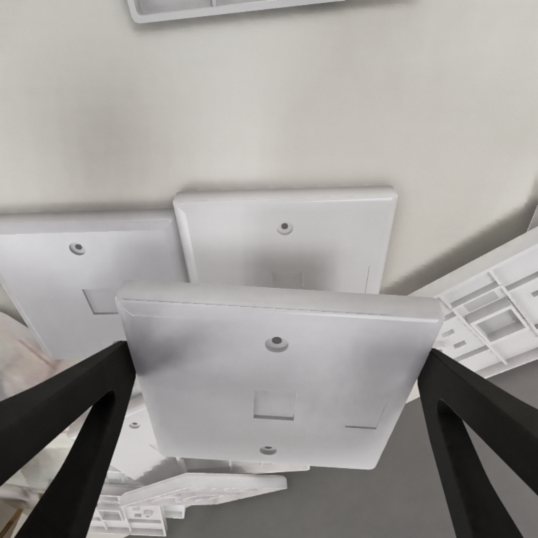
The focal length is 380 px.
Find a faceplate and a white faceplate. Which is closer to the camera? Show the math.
Faceplate: pixel (214, 492), depth ≈ 27.6 cm
White faceplate: pixel (316, 412), depth ≈ 12.7 cm
Compare the depths: 12.7 < 27.6
Closer: white faceplate
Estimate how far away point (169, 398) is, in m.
0.126
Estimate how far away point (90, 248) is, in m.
0.161
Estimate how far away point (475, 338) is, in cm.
19.4
